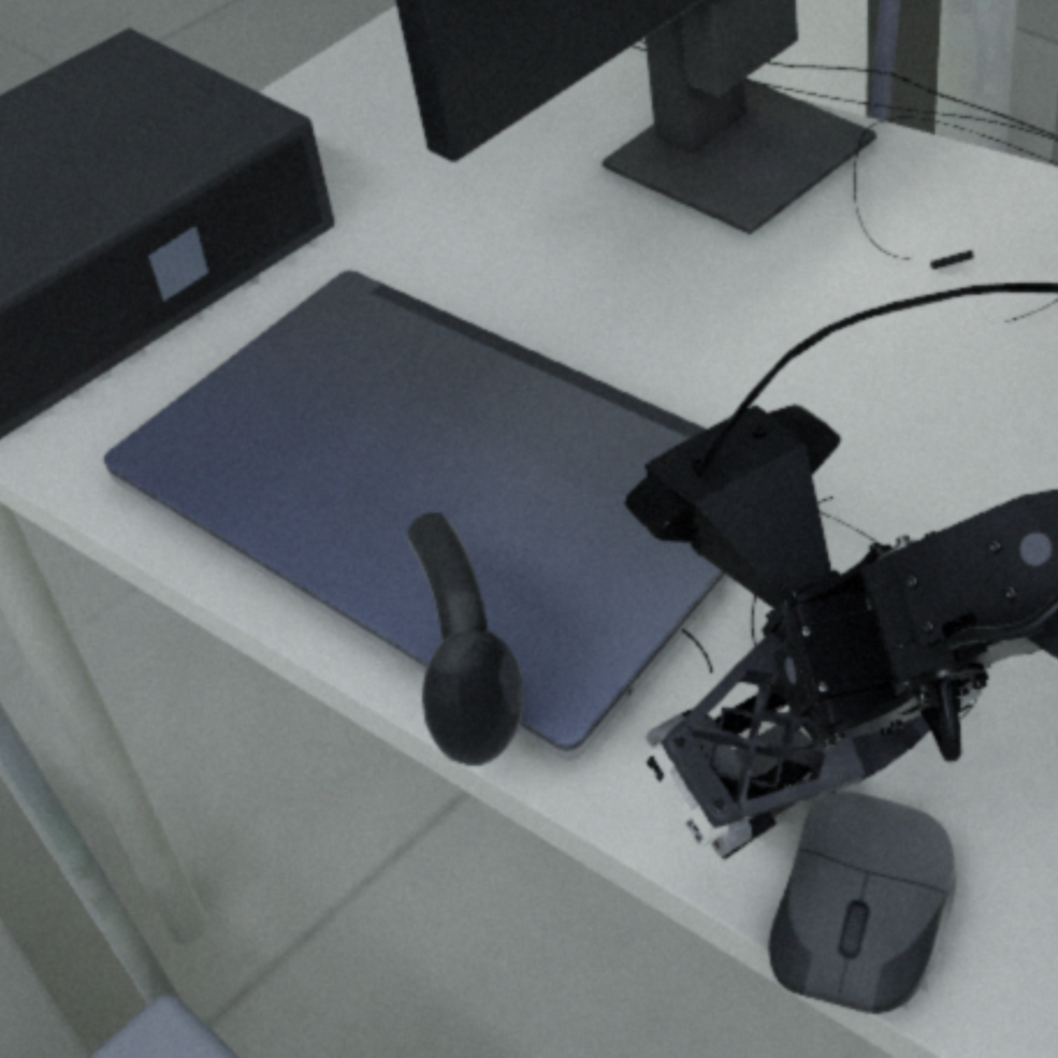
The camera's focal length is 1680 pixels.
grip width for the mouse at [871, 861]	0.072 m
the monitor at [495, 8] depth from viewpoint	0.918 m
